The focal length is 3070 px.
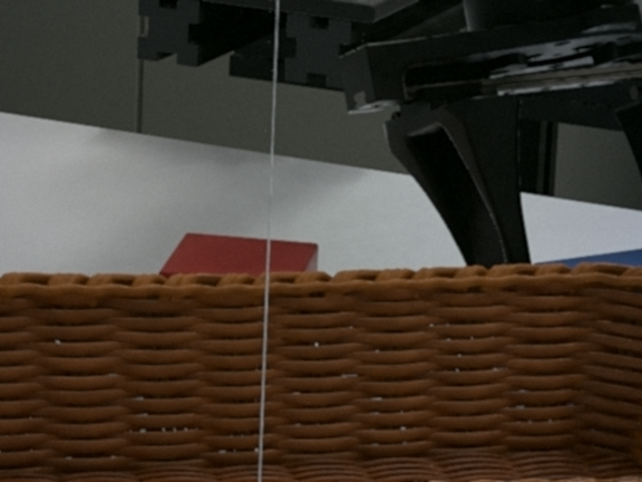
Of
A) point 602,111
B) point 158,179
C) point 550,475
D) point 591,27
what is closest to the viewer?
point 550,475

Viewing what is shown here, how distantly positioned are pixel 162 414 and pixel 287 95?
2.055 metres

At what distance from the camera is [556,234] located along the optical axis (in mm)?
1233

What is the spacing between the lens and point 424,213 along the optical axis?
125.4cm

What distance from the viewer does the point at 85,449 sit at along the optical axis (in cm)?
92.1

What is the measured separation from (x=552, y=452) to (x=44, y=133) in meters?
0.458

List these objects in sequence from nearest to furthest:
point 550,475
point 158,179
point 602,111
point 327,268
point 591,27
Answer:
point 550,475, point 591,27, point 327,268, point 158,179, point 602,111

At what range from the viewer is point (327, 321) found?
0.943 meters

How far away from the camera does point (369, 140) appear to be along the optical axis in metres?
2.956

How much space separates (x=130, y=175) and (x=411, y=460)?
1.240ft

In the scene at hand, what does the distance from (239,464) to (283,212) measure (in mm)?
324

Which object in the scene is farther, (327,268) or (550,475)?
(327,268)

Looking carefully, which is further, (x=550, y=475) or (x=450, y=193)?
(x=450, y=193)

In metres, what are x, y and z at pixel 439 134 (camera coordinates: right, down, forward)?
(0.039, -0.035, 1.019)

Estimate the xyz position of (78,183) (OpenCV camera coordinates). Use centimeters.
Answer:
(-10.1, -2.4, 127.7)

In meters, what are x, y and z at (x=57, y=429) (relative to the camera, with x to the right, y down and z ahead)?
(-0.079, 0.056, 0.920)

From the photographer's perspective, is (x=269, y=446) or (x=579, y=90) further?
(x=579, y=90)

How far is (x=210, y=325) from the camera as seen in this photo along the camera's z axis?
0.935 m

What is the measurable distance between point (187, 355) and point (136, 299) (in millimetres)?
23

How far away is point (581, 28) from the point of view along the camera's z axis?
1002 mm

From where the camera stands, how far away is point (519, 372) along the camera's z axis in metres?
0.958

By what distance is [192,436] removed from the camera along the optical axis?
930 mm

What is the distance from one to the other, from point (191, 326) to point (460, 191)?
127 millimetres
